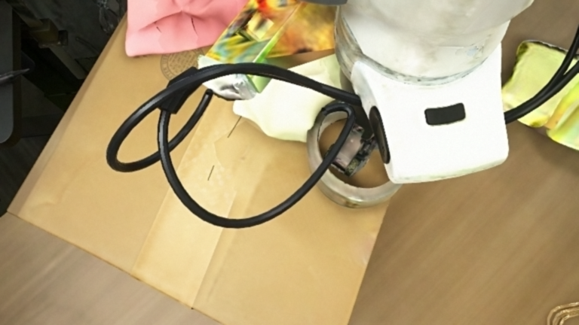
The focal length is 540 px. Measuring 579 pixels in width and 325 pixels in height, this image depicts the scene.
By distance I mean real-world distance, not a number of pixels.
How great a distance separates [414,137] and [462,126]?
0.026 metres

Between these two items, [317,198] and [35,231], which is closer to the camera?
[317,198]

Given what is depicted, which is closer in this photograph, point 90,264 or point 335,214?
point 335,214

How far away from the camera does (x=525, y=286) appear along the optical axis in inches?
29.65

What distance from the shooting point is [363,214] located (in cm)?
52.4

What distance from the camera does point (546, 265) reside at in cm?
75.9

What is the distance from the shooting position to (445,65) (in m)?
0.261

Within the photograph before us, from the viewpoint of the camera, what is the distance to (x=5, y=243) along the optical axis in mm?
790

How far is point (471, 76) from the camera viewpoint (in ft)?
0.930

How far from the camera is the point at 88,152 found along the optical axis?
54.7cm

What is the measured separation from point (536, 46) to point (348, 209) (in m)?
0.464

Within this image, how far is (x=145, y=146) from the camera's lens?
0.547 m

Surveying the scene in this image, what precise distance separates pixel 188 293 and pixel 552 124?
0.575m

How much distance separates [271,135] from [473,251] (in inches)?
15.65

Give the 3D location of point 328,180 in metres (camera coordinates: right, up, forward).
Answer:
(0.034, -0.016, 0.482)

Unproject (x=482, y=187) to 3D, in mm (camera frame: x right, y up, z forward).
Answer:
(280, -37, 790)

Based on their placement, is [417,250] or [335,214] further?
[417,250]
